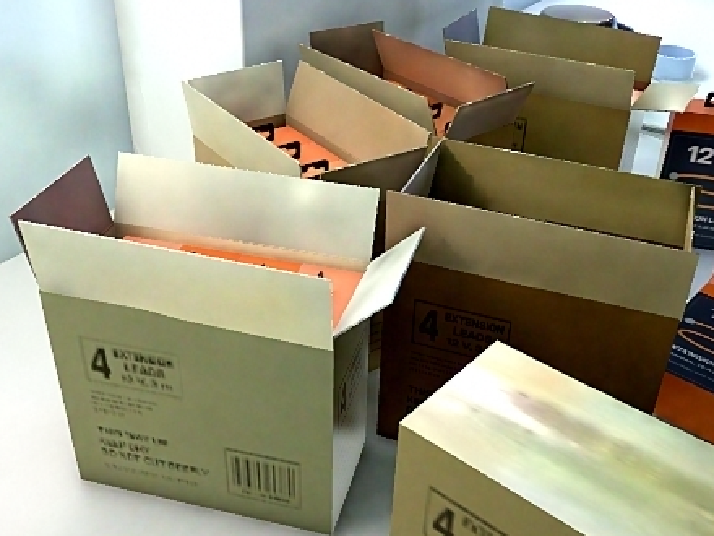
distance from camera to the brown carton @ [268, 359]	23.0 inches
the spot at [627, 483] or the spot at [541, 302] in front	The spot at [627, 483]
which nearer the spot at [348, 41] or the spot at [343, 161]	The spot at [343, 161]
more distant: the spot at [521, 377] or the spot at [161, 389]	The spot at [161, 389]
lens-to-spot at [604, 185] distance	26.9 inches
